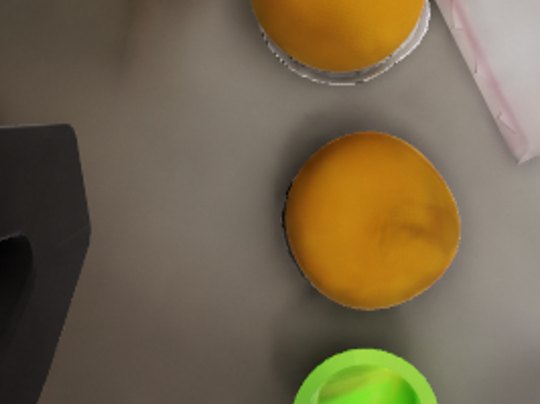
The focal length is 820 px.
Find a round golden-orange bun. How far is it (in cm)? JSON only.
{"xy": [384, 250], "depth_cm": 39.3}
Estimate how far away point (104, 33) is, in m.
0.43
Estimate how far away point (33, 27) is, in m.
0.43
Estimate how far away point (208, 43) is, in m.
0.43
